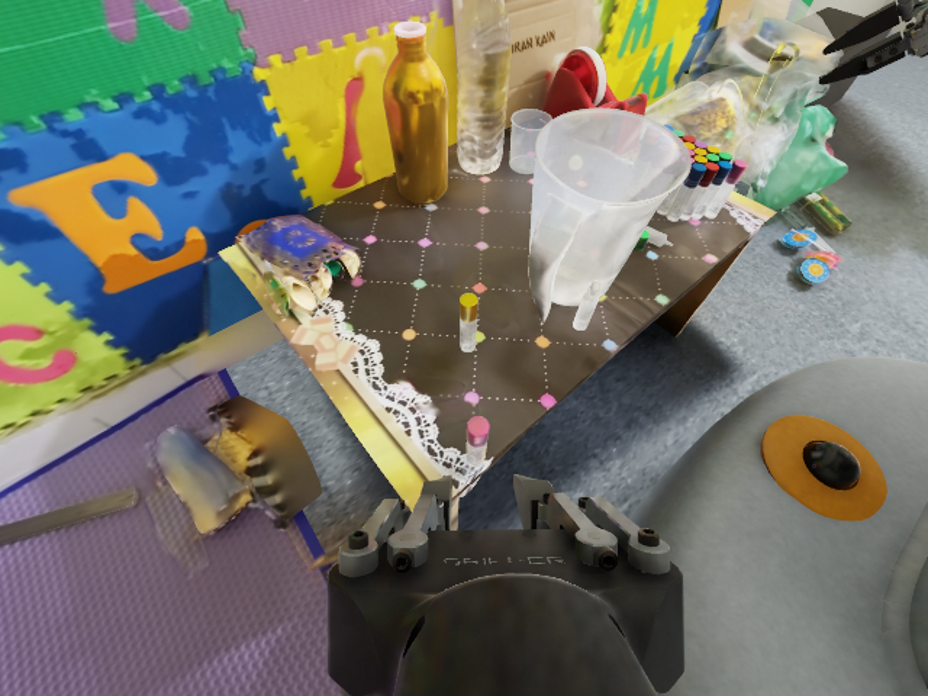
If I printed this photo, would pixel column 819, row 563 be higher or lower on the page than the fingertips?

lower

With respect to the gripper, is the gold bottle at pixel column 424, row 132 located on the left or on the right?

left

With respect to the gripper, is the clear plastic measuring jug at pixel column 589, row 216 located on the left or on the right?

right

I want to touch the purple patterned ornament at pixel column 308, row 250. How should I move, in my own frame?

left 188 millimeters / up 189 millimeters / forward 240 millimeters

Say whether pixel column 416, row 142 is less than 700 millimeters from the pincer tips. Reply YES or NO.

YES

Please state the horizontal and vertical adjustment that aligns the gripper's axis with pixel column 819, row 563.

right 263 millimeters / down 91 millimeters

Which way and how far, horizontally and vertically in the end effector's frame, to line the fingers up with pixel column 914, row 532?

right 345 millimeters / down 72 millimeters

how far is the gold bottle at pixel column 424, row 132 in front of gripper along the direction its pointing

249 millimeters

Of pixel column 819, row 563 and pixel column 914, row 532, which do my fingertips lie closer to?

pixel column 819, row 563

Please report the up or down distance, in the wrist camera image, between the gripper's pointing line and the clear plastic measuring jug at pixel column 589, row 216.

up 186 millimeters

